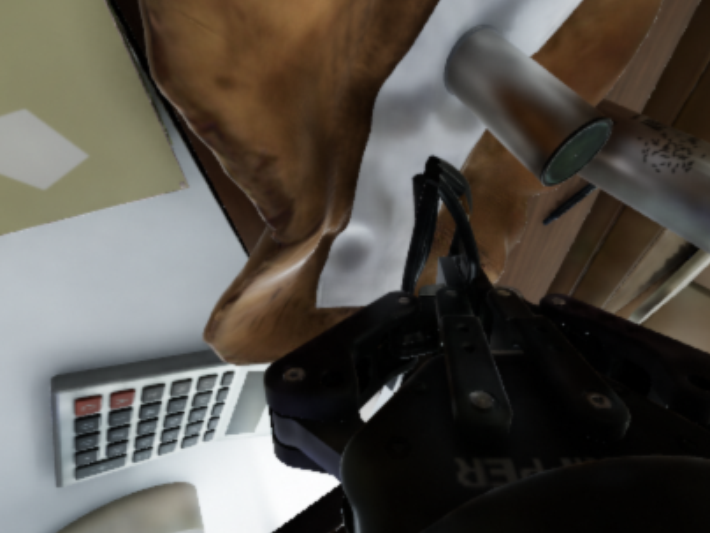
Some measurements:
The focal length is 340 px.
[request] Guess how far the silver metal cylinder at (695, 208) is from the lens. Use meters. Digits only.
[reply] 0.175
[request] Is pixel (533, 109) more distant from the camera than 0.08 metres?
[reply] Yes.
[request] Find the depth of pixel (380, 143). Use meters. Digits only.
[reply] 0.163
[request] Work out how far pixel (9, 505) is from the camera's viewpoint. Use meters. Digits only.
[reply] 0.257
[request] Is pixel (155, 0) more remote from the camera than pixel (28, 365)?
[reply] No.
